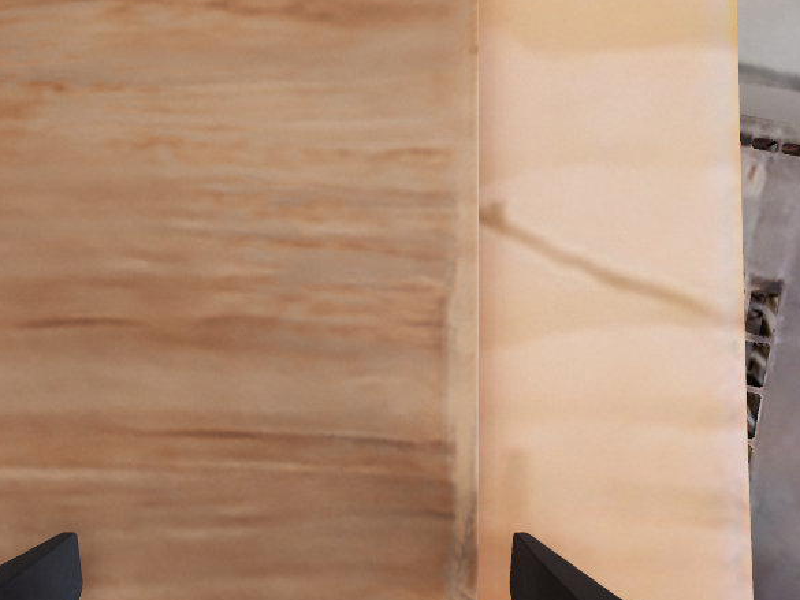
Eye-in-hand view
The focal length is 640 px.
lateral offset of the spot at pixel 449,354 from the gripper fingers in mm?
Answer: My estimate is 33 mm to the right.
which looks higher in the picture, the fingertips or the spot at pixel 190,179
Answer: The spot at pixel 190,179 is higher in the picture.
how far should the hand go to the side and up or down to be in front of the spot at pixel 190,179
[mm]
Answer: The offset is 27 mm to the left and 73 mm up.
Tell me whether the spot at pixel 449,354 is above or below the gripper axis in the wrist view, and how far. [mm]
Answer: Go 38 mm up.
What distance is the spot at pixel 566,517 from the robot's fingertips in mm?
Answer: Distance is 63 mm.
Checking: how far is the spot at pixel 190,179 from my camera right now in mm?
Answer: The camera is 153 mm from the spot at pixel 190,179.
